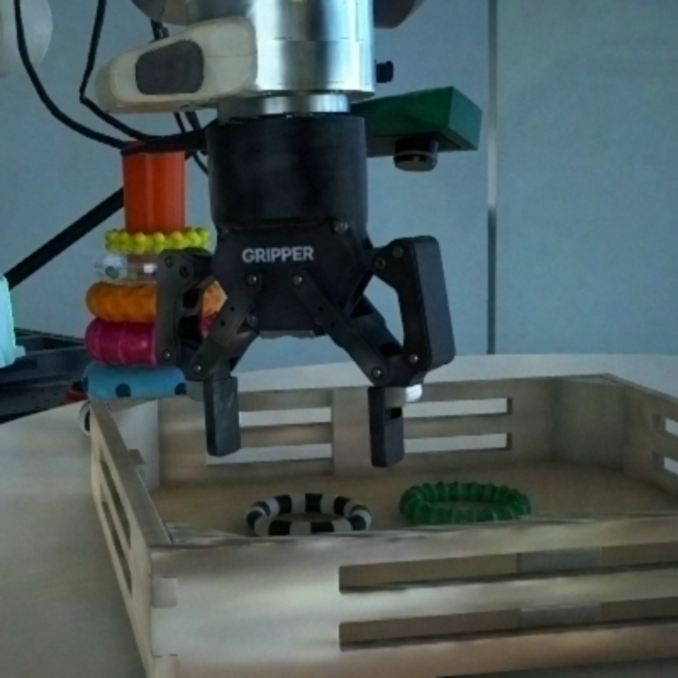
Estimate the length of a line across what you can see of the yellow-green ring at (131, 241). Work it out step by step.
Physical span: about 6.3 cm
Edges: (107, 240), (206, 238)
Span in the image = sqrt((206 - 107)^2 + (240 - 238)^2) = 99 px
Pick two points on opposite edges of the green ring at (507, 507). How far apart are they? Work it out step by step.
Physical span: about 6.4 cm
Edges: (398, 506), (528, 497)
Span in the image = sqrt((528 - 398)^2 + (506 - 497)^2) = 130 px
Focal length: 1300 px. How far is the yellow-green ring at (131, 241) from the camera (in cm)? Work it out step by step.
Distance = focal length * physical span / span in the image = 1300 * 6.3 / 99 = 82.7 cm
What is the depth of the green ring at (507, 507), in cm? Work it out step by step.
Distance = focal length * physical span / span in the image = 1300 * 6.4 / 130 = 64.0 cm
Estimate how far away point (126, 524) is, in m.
0.54
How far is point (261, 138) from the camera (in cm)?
58.3
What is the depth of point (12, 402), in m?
1.23
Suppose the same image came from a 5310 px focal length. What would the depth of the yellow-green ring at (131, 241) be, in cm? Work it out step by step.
Distance = focal length * physical span / span in the image = 5310 * 6.3 / 99 = 337.9 cm
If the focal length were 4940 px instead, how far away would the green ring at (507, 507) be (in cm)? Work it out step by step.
Distance = focal length * physical span / span in the image = 4940 * 6.4 / 130 = 243.2 cm
